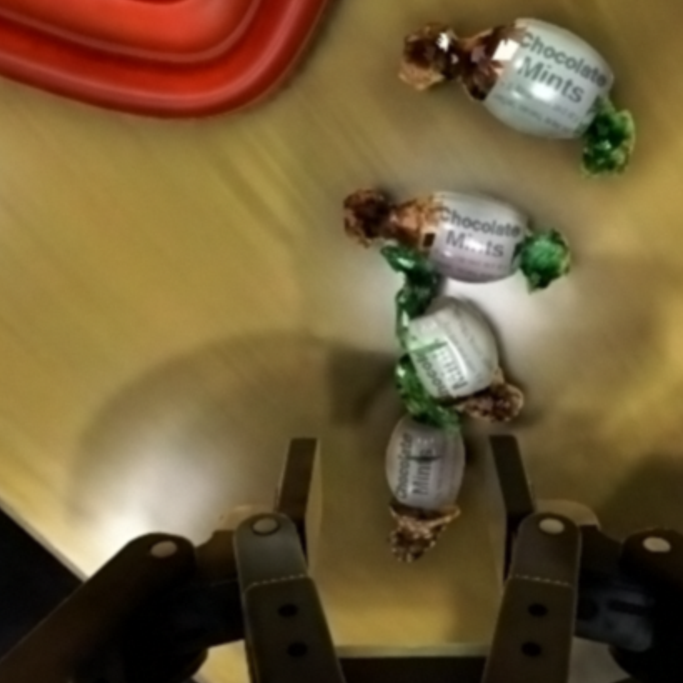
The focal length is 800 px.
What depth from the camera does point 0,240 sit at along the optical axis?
0.668 feet

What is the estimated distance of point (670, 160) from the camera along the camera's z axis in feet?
0.606

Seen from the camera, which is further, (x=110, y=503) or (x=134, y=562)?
(x=110, y=503)

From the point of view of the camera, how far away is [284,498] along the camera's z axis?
6.58 inches

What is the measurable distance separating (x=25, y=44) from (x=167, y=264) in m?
0.055

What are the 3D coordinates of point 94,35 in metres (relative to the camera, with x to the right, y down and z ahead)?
(-0.052, -0.065, 0.180)

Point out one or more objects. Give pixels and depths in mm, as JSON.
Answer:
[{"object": "wrapped mint", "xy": [420, 465], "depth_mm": 198}]

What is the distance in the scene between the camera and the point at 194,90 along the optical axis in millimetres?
177

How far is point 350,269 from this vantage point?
0.199 m

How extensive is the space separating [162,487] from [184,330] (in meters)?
0.048

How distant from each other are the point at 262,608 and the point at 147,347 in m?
0.102

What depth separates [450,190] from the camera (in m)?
0.182

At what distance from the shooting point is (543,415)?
0.209 m

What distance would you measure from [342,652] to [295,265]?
0.102 metres

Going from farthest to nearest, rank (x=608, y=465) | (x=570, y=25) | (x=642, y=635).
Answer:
1. (x=608, y=465)
2. (x=570, y=25)
3. (x=642, y=635)

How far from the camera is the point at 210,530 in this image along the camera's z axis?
0.753 feet

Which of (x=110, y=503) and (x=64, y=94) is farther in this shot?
(x=110, y=503)

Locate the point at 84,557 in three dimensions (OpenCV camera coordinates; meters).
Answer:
(-0.075, 0.063, 0.236)
